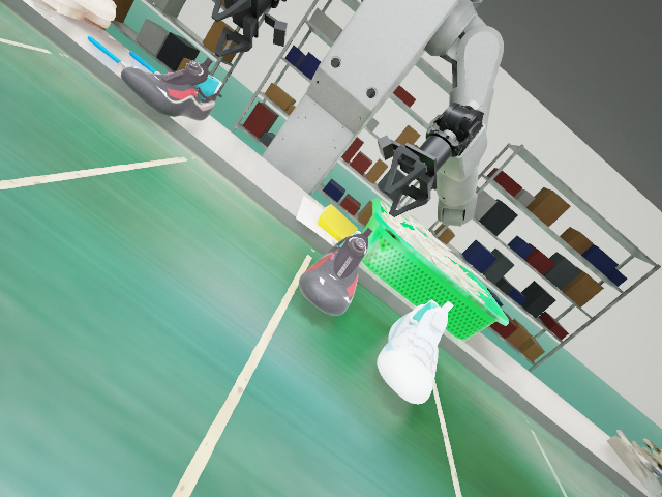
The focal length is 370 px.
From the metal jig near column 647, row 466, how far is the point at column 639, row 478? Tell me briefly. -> Straight line: 5.1 cm.
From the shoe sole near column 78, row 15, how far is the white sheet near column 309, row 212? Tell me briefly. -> Straight line: 71.3 cm.
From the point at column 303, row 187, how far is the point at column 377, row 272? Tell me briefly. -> Straight line: 41.5 cm.
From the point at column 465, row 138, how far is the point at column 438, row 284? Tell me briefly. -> Straight line: 31.3 cm.
